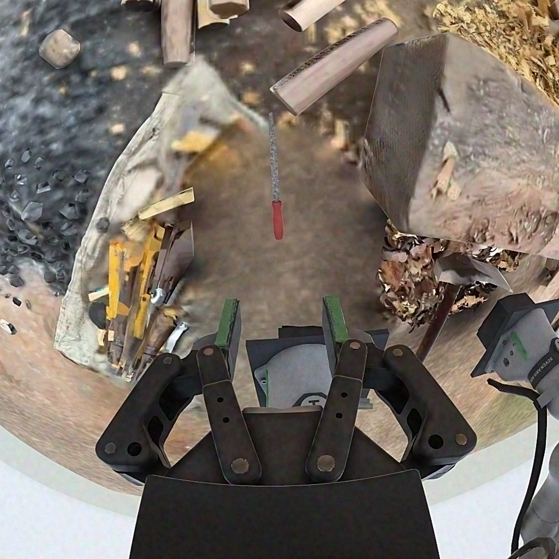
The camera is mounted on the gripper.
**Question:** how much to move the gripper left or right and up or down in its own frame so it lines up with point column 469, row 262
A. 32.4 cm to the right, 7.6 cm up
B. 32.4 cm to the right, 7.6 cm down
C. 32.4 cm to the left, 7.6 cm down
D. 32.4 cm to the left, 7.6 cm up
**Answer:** B

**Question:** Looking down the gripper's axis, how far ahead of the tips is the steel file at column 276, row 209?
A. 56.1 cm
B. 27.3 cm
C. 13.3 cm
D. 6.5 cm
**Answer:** B

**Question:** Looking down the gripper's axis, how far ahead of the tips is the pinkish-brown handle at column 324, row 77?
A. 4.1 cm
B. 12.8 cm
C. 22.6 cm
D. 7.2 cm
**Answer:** C

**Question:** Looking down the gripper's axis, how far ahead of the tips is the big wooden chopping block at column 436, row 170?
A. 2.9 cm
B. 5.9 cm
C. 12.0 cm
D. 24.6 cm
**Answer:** C

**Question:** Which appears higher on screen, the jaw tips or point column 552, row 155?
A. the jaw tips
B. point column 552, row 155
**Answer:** B

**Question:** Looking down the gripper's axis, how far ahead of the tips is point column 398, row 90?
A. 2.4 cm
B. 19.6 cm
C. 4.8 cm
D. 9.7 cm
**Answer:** B

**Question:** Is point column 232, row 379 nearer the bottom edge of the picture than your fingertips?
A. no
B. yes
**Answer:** B

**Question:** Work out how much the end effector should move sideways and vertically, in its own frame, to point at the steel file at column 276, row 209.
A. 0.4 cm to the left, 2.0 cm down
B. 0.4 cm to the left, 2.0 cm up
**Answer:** A

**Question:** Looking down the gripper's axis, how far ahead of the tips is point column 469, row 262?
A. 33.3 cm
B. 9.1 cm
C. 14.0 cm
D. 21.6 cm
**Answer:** D

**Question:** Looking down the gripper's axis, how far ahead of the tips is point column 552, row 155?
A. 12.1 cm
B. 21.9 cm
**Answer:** A

